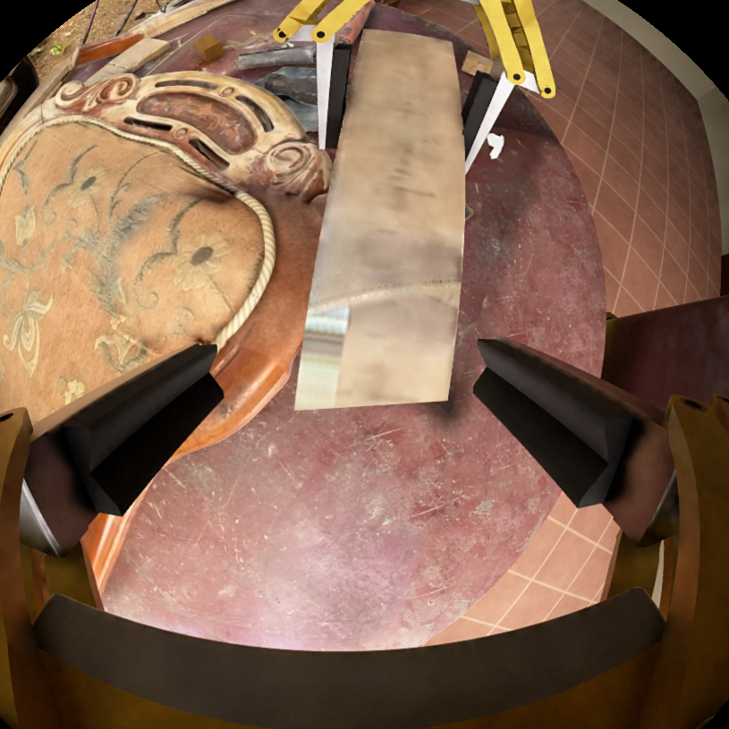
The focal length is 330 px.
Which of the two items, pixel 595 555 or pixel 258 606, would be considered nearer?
pixel 258 606

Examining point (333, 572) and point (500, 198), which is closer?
point (333, 572)

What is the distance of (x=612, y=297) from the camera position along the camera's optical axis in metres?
1.23

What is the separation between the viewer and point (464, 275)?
0.33m

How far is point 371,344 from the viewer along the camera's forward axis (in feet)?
0.47

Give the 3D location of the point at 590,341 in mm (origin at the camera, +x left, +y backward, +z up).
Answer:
(-276, -337, 36)

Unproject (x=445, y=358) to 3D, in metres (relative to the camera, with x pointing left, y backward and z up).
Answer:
(-0.037, -0.147, 0.003)

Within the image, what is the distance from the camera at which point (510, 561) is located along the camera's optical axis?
0.31 metres

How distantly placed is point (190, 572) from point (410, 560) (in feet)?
0.82

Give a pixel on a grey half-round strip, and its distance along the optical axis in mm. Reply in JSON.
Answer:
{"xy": [244, 63], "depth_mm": 303}

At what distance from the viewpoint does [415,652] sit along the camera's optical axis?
0.01 m

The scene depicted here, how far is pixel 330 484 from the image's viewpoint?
0.990 feet

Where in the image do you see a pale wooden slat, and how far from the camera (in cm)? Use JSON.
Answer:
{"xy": [405, 107], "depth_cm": 15.4}

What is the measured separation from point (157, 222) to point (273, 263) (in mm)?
114

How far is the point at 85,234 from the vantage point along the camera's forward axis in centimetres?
21.1

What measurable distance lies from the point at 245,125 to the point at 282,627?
54.7 cm

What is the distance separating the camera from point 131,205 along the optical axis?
0.714 ft

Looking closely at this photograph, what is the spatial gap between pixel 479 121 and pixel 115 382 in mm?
207

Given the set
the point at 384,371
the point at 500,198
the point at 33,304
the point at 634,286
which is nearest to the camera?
the point at 384,371
